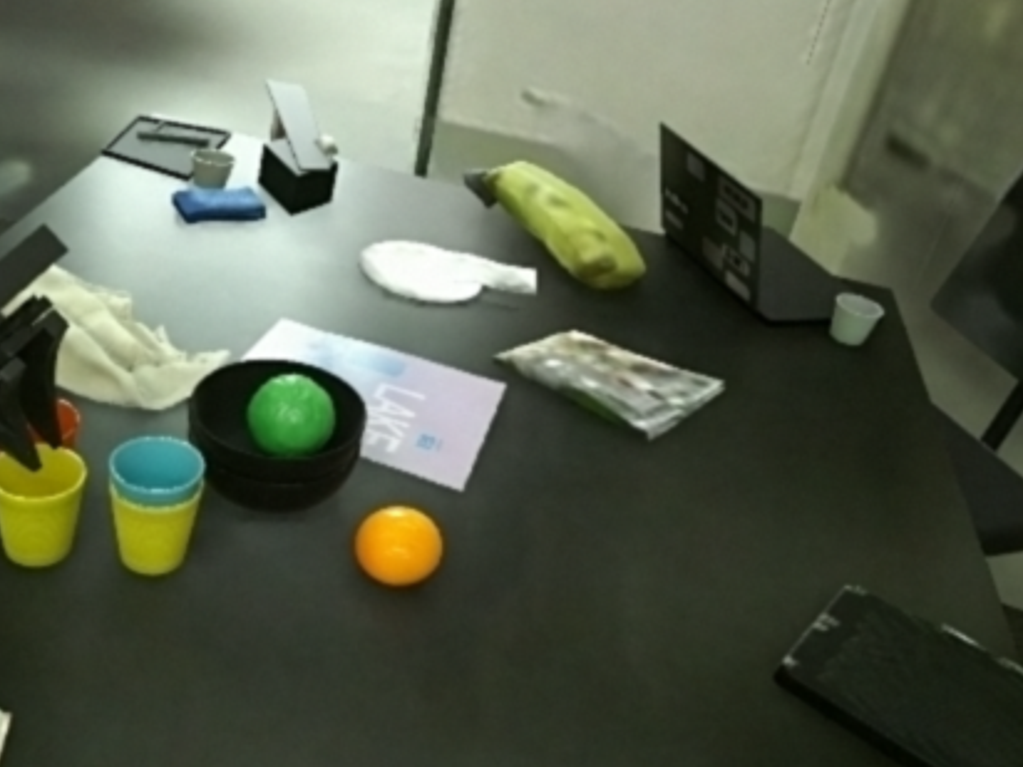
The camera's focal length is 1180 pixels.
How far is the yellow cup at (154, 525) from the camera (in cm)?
97.3
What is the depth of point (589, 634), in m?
1.063
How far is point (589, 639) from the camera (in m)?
1.058
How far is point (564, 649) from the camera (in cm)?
104.1
